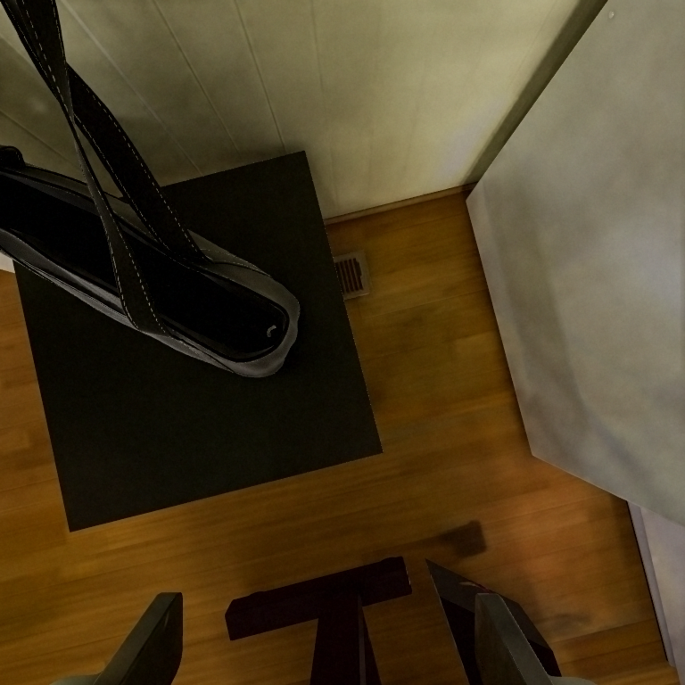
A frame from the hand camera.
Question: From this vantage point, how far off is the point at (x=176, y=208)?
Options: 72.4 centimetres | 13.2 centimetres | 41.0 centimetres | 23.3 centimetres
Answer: 72.4 centimetres

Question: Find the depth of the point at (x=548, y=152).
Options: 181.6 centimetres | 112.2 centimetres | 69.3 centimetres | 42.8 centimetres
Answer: 69.3 centimetres

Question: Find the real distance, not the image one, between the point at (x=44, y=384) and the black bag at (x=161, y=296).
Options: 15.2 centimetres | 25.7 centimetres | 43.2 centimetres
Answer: 25.7 centimetres

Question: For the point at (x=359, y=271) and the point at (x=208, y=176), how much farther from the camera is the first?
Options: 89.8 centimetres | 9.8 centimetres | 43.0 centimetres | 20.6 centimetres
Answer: 43.0 centimetres

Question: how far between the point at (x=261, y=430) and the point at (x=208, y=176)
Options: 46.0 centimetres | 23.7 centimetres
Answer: 46.0 centimetres

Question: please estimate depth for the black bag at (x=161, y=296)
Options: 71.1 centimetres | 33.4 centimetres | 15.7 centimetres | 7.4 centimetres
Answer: 71.1 centimetres

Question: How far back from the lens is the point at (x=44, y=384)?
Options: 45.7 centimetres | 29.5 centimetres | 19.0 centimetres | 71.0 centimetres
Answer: 71.0 centimetres

